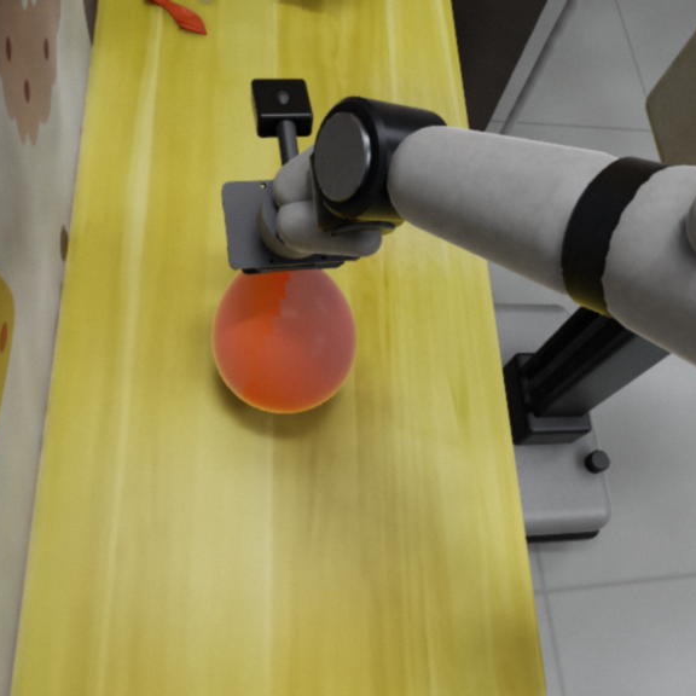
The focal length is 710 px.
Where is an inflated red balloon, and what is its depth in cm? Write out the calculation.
Location: (296, 348)
Edge pixels: (211, 342), (357, 339)
Size in the image = sqrt((357 - 211)^2 + (342 - 339)^2) = 146 px
Physical size: about 12.8 cm
Distance from the camera = focal length * physical size / size in the image = 710 * 12.8 / 146 = 62.2 cm
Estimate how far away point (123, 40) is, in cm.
83.6
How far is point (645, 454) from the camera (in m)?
1.606
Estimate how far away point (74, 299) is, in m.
0.697
